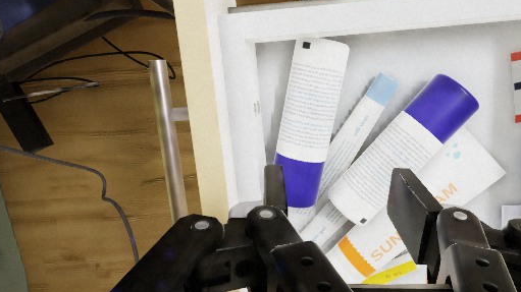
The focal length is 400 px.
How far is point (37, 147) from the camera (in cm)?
100.9
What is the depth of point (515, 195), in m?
0.32
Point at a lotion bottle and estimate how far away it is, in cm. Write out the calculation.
Pixel: (301, 159)
Edges: (290, 206), (324, 38)
Span in pixels = √((324 - 290)² + (206 - 38)²) = 171 px
Actual span ≈ 11.7 cm
Depth = focal length × actual span / span in pixels = 400 × 11.7 / 171 = 27.4 cm
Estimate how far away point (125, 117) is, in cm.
104.1
